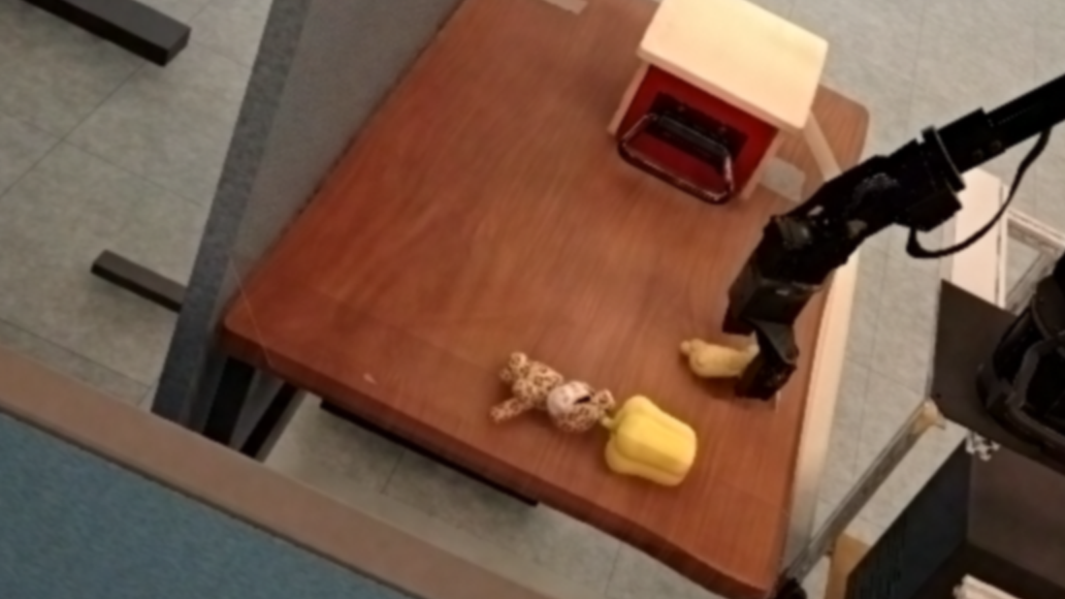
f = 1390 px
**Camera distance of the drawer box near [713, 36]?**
approx. 118.7 centimetres

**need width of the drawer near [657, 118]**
approx. 11.6 centimetres

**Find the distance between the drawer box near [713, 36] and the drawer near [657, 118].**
approx. 8.8 centimetres

